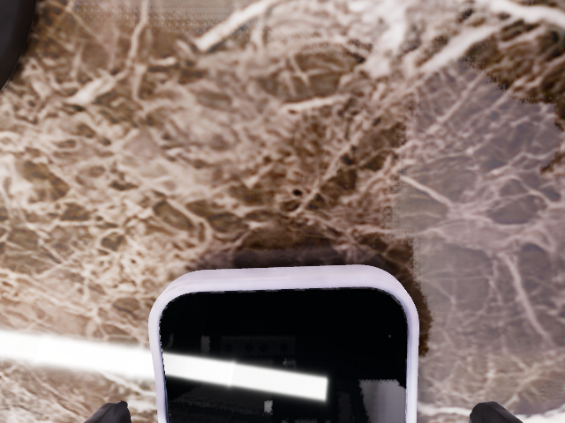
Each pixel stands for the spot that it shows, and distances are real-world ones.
A straight line from the spot at pixel x=97, y=261 to the spot at pixel x=162, y=341 would be 3.4 cm long.
The distance between the lens and the spot at pixel x=97, y=261 is 10.9 cm.
Measured in 3D, the distance from the spot at pixel x=427, y=323 to the spot at pixel x=500, y=23 is 8.8 cm.
The range from the camera to the spot at pixel x=427, y=323 is 11.0 cm.
From the lens, the spot at pixel x=392, y=263 is about 10.7 cm away.
In camera coordinates, the spot at pixel x=267, y=182 has a depth of 10.3 cm.
From the viewpoint of this photo, the spot at pixel x=500, y=23 is 9.3 cm away.
